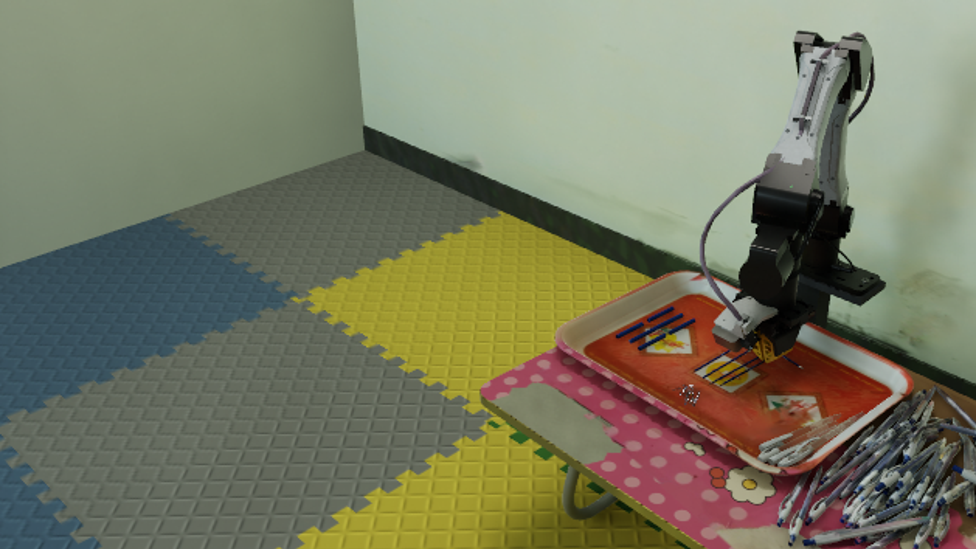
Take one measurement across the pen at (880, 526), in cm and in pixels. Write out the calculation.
Physical size ≈ 15.0 cm
Edge pixels: (802, 542), (929, 517)
Apparent size = √((929 - 802)² + (542 - 517)²) = 129 px
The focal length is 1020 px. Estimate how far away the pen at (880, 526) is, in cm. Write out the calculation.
Depth = focal length · physical size / apparent size = 1020 · 15.0 / 129 = 118.6 cm
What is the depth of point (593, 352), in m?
1.473
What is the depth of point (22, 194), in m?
2.189
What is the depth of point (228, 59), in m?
2.441
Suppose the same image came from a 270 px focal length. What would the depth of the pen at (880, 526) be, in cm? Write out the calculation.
Depth = focal length · physical size / apparent size = 270 · 15.0 / 129 = 31.4 cm
